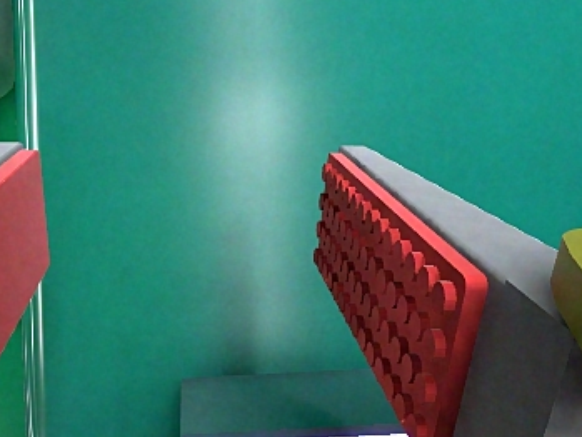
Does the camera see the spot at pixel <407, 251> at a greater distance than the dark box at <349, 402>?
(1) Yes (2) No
2
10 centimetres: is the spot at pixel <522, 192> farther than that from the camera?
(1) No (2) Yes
2
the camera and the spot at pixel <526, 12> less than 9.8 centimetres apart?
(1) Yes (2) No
2
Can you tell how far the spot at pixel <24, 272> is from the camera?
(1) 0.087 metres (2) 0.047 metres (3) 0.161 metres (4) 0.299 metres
1
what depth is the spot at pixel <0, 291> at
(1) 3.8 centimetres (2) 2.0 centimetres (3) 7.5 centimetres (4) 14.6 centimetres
3
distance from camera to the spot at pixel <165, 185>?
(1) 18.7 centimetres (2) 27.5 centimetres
1
